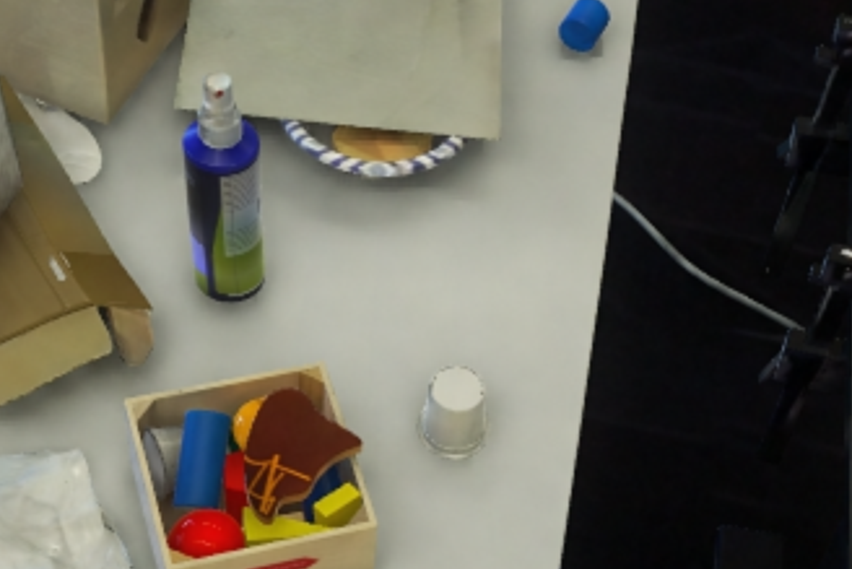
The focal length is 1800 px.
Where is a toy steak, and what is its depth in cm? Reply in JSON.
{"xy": [276, 450], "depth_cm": 111.2}
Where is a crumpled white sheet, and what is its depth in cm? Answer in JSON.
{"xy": [63, 541], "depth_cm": 114.6}
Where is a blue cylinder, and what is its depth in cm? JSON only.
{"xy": [211, 429], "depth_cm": 112.2}
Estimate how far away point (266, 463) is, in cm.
110.7
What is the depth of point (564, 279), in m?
1.308
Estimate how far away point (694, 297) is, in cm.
230.4
